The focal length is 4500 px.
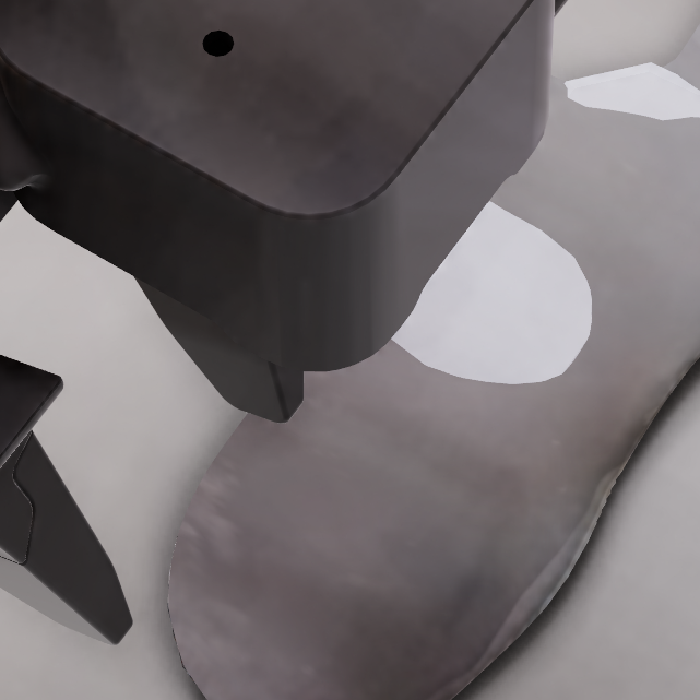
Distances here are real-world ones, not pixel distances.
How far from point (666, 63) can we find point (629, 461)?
69mm

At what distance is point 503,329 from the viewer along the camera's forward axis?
634 mm

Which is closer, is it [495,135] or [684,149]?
[495,135]

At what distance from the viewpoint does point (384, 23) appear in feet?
1.510

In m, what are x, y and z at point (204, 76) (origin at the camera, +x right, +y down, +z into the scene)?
(-0.015, -0.028, 0.457)

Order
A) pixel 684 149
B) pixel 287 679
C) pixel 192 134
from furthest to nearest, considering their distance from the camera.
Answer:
pixel 684 149, pixel 287 679, pixel 192 134

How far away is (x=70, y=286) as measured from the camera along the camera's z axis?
65.1 centimetres

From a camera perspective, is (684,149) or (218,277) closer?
(218,277)

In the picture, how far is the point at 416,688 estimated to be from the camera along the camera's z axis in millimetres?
604

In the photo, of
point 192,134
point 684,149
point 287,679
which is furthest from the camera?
point 684,149

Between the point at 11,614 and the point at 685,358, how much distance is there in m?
0.100

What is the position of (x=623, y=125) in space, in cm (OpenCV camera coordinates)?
(3.9, -3.3, 65.1)

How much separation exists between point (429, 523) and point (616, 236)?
2.12 inches

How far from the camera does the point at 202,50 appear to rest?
45.9cm

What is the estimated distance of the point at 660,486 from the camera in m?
0.624

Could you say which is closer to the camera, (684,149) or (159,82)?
(159,82)

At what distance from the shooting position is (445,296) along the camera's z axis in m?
0.638

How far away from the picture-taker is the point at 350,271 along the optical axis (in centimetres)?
45.9

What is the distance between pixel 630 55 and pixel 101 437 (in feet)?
0.324

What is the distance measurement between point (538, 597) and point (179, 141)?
6.71 inches

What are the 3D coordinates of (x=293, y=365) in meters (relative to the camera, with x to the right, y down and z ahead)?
(-0.006, 0.002, 0.474)

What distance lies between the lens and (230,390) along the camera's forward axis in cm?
59.0
